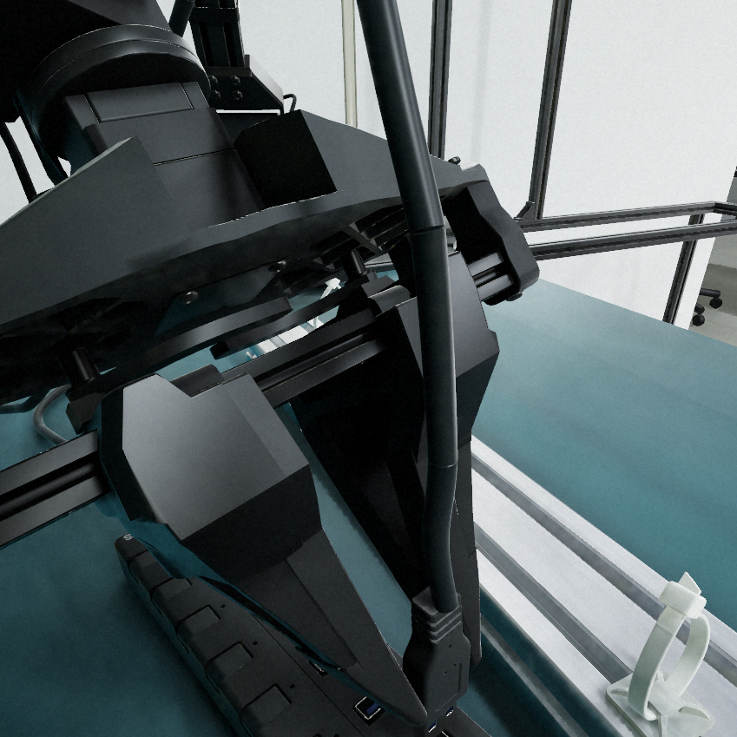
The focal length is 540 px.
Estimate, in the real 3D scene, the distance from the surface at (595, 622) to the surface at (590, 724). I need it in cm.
3.2 cm.
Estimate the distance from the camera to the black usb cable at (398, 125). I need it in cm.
7.9 cm.
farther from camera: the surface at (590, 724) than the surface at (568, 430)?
No.
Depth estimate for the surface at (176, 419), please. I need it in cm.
8.3 cm.
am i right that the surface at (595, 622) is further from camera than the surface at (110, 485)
Yes.
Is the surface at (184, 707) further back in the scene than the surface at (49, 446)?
No.
